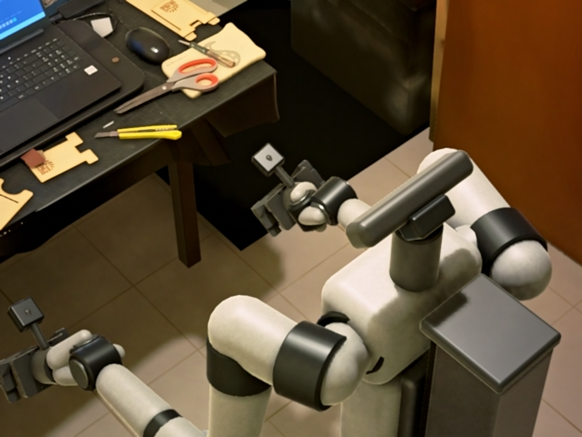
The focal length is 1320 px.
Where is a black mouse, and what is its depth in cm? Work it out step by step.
Position in the image: (158, 47)
Opposite edges: (139, 58), (156, 34)
Size in pixels = sqrt((156 - 139)**2 + (58 - 34)**2) = 29 px
True size ~ 5.8 cm
Depth = focal length * true size / size in pixels = 1320 * 5.8 / 29 = 264.0 cm
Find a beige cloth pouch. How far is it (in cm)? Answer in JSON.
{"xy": [232, 41], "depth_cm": 258.7}
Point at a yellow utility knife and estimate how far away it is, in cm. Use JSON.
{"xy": [159, 131], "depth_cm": 243.3}
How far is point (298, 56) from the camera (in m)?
3.653
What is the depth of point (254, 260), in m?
3.185
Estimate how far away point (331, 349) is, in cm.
154.2
